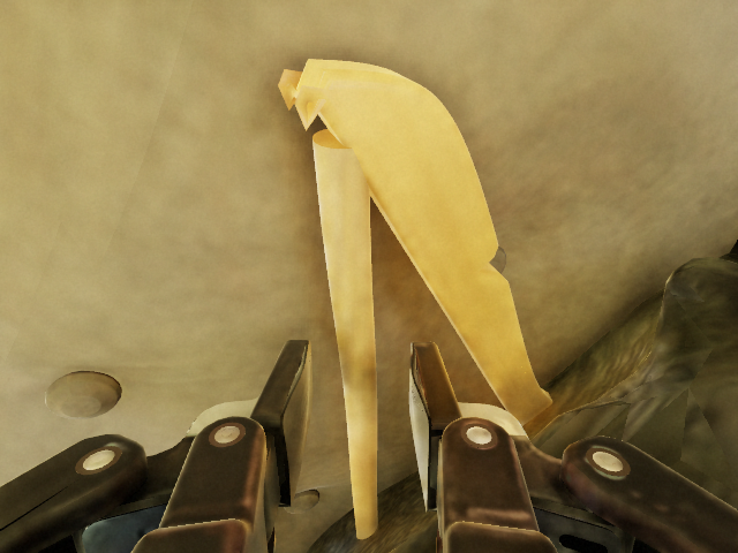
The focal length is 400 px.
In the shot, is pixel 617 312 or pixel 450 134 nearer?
pixel 450 134

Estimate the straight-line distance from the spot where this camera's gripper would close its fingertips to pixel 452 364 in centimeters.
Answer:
7.4

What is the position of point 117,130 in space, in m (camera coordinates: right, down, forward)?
(-0.048, -0.028, 0.076)

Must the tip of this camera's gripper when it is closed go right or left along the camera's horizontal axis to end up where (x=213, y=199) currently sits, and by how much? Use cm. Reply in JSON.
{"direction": "left", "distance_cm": 3.0}

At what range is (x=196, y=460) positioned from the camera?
0.202 feet

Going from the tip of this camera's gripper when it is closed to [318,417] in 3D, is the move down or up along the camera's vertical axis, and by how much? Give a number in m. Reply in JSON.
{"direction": "down", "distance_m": 0.027}

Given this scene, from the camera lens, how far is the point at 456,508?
53 mm

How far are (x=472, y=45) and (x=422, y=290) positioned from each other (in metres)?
0.08

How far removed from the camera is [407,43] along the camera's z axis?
8.3 centimetres

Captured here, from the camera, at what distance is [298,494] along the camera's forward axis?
218mm

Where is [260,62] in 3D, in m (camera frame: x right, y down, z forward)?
(-0.020, -0.039, 0.074)

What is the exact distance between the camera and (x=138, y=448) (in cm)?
6.5

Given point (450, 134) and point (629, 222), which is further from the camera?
point (629, 222)

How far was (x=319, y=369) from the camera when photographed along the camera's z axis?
13.9 cm

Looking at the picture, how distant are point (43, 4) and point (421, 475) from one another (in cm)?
11.4

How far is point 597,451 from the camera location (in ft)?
0.21

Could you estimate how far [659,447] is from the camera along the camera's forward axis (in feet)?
0.31

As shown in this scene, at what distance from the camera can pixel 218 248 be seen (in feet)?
0.31

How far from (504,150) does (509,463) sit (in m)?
0.08

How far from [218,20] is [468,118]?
0.06 meters

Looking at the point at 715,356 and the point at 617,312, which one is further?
the point at 617,312

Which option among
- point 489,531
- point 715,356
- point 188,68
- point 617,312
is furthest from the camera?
point 617,312

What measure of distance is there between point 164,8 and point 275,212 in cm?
4.1

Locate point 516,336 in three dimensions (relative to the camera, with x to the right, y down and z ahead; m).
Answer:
(0.047, 0.019, 0.129)

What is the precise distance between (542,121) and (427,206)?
0.05 metres

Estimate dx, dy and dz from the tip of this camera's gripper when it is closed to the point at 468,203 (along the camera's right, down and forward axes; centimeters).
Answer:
(2.4, -4.3, -2.9)

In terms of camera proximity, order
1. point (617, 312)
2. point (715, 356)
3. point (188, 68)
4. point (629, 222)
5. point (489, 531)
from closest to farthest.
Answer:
point (489, 531)
point (188, 68)
point (715, 356)
point (629, 222)
point (617, 312)
